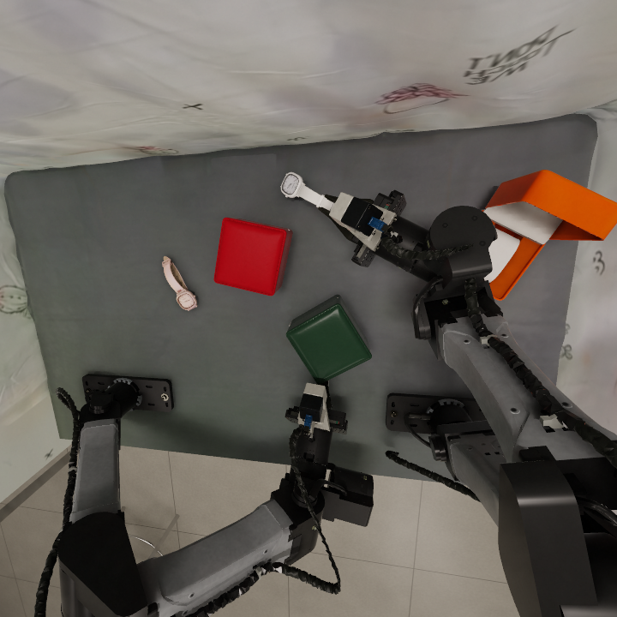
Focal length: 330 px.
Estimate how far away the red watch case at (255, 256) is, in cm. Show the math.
Real span ≈ 11.2 cm
Edge pixels: (217, 249), (286, 263)
Apparent span = √((286 - 217)² + (263 - 249)²) = 70 px
Depth = focal length × real span / apparent span = 330 × 11.2 / 70 = 52.8 cm
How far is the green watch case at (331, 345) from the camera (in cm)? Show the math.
Real span ≈ 11.7 cm
Edge pixels: (310, 309), (346, 371)
Apparent span = √((346 - 310)² + (371 - 309)²) = 72 px
Depth = focal length × real span / apparent span = 330 × 11.7 / 72 = 53.6 cm
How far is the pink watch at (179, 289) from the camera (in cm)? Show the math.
Real span ≈ 10.1 cm
Edge pixels: (162, 262), (192, 308)
Apparent span = √((192 - 162)² + (308 - 262)²) = 55 px
Depth = focal length × real span / apparent span = 330 × 10.1 / 55 = 60.6 cm
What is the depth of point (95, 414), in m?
0.558
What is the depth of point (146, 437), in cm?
72.2
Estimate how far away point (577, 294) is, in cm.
49.4
